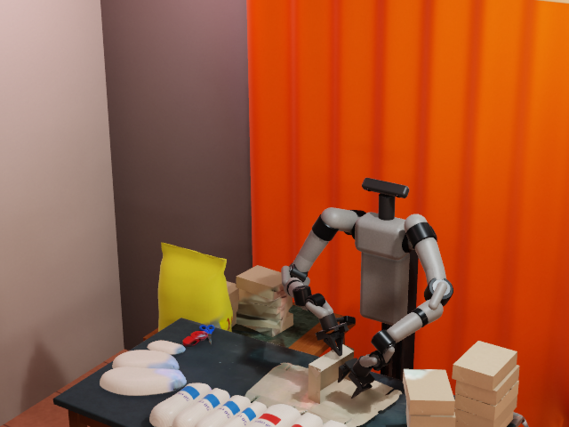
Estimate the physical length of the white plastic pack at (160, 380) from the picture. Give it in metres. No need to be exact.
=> 0.3m
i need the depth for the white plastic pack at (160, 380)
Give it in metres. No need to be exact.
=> 3.8m
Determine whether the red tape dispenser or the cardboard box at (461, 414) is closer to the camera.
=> the cardboard box
